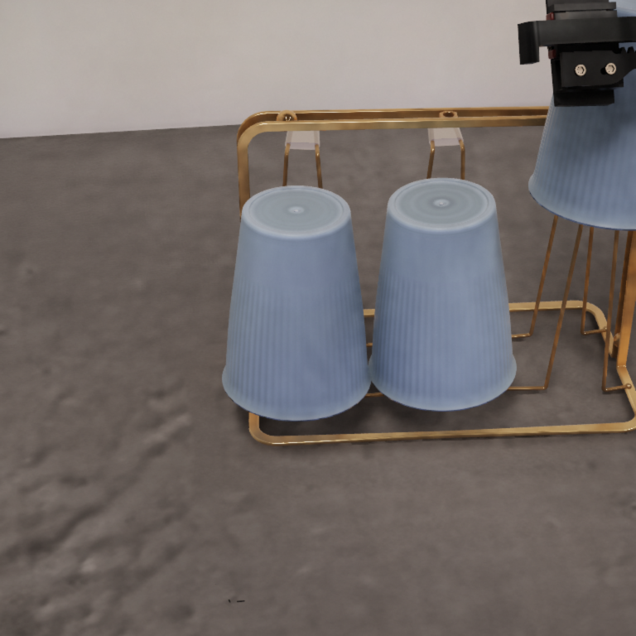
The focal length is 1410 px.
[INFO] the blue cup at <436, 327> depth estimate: 75.4 centimetres.
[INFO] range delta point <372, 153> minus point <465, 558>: 36.1 centimetres.
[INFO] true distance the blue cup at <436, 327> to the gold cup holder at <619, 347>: 16.2 centimetres.
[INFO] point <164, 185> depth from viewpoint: 106.5 centimetres.
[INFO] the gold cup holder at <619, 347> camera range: 86.1 centimetres.
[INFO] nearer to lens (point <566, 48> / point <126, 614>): Point <566, 48>.
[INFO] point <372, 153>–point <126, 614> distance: 50.0 centimetres.
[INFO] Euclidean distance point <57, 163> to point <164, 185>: 9.2 centimetres.
